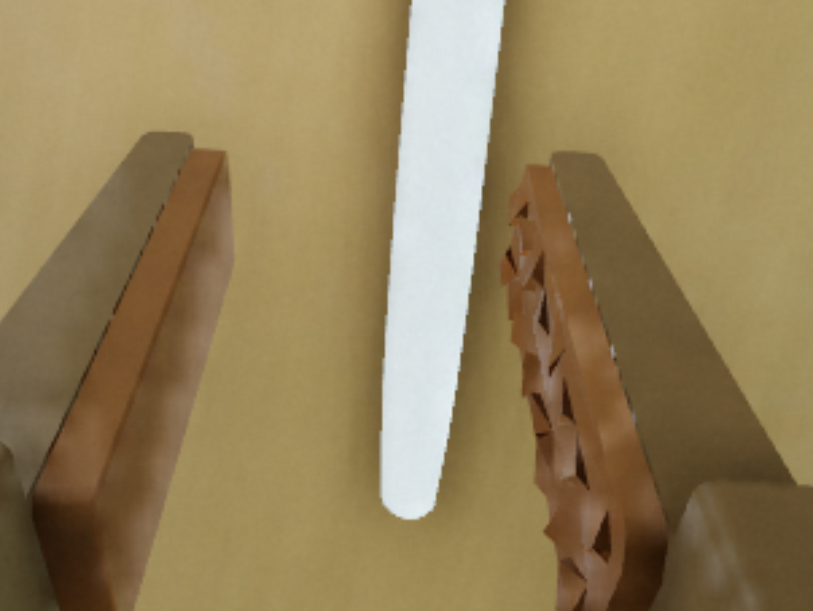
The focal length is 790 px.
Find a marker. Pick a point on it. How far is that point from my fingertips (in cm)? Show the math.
Where the fingertips would meet: pixel (367, 213), depth: about 6.9 cm
Marker: pixel (445, 41), depth: about 9.9 cm
Ahead = object depth - fingertip depth = 9.9 - 6.9 = 3.0 cm
Right of the fingertips: about 1.0 cm
Down from the fingertips: about -2.1 cm
Total distance = sqrt(ahead^2 + right^2 + down^2) = sqrt(3.0^2 + 1.0^2 + (-2.1)^2) = 3.8 cm
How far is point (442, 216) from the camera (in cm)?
10.4
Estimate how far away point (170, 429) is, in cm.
5.1
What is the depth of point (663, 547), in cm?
3.7
